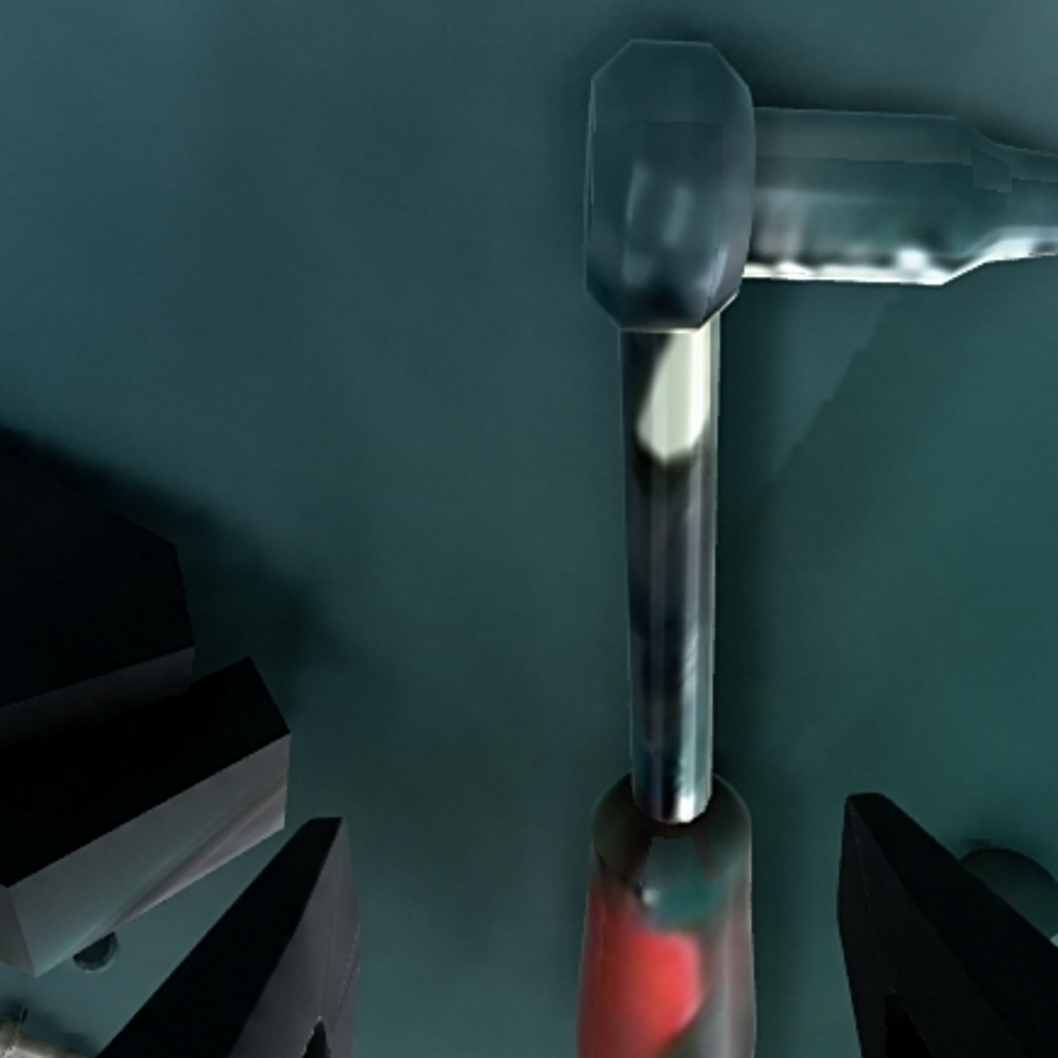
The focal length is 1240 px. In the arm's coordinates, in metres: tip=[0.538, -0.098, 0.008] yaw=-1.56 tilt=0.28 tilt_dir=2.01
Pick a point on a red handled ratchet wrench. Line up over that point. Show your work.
Red handled ratchet wrench: pixel (645, 1042)
Going straight down, the gripper lands at: (680, 529)
Error right in the image ≈ -0.003 m
Error up in the image ≈ -0.088 m
Image right, in the arm's axes = (cos(yaw), sin(yaw)) = (cos(-1.56), sin(-1.56)) = (0.011, -1.000)
Image up, in the arm's axes = (-sin(yaw), cos(yaw)) = (1.000, 0.011)
Move = error right × image right + error up × image up = -0.003 × (0.011, -1.000) + (-0.088) × (1.000, 0.011) = (-0.088, 0.002) m
New position = tip + move = (0.538, -0.098) + (-0.088, 0.002) = (0.450, -0.096) m
Length of the move = √((-0.088)² + 0.002²) = 0.088 m
Already lined up (within 0.02 m)? 0.088 ≥ 0.02, so no
